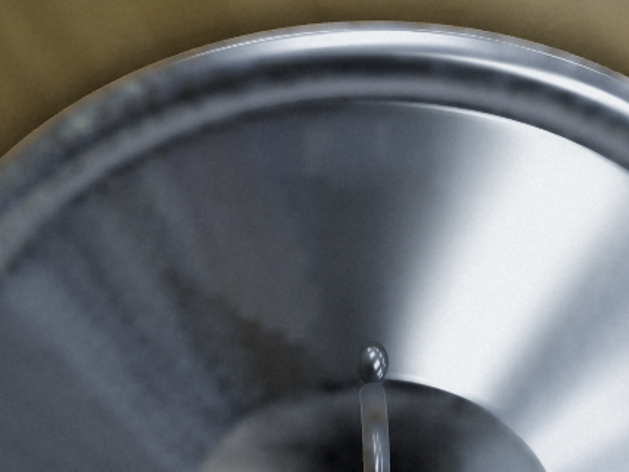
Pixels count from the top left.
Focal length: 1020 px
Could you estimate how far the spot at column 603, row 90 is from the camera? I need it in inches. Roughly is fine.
4 in.
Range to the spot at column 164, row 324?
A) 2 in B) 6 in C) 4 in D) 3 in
C) 4 in
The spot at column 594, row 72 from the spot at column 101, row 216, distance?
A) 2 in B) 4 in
A) 2 in
